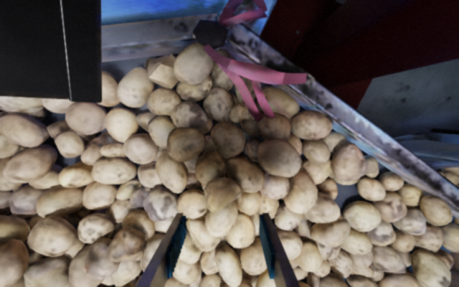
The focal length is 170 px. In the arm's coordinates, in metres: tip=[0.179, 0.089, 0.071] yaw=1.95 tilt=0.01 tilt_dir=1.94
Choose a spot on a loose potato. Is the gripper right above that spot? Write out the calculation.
Loose potato: at (220, 191)
Where the gripper would land: (223, 204)
Gap right in the image: about -0.004 m
Gap up in the image: about 0.015 m
Image right, in the arm's axes = (cos(yaw), sin(yaw)) = (cos(1.95), sin(1.95)) = (-0.370, 0.929)
Image up, in the arm's axes = (-sin(yaw), cos(yaw)) = (-0.929, -0.370)
Move = gap right * image right + gap up * image up = -0.004 * (-0.370, 0.929) + 0.015 * (-0.929, -0.370) = (-0.012, -0.009) m
Goal = tip + move = (0.179, 0.089) + (-0.012, -0.009) = (0.167, 0.080) m
Length of the move = sqrt((-0.012)^2 + (-0.009)^2) = 0.015 m
Lined up (within 0.02 m)? 0.015 < 0.02, so yes
